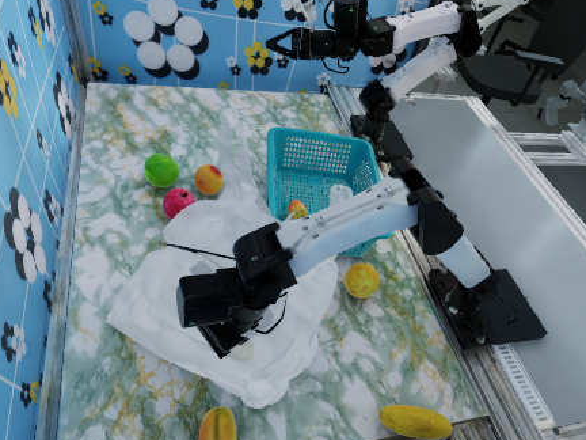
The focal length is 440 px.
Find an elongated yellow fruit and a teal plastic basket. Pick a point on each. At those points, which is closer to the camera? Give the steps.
Elongated yellow fruit: at (417, 421), depth: about 72.1 cm
Teal plastic basket: at (356, 159), depth: about 113.2 cm
Compare the depths: 72.1 < 113.2
Closer: elongated yellow fruit
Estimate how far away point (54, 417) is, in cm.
67.5
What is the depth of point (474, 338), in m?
0.88
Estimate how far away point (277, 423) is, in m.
0.72
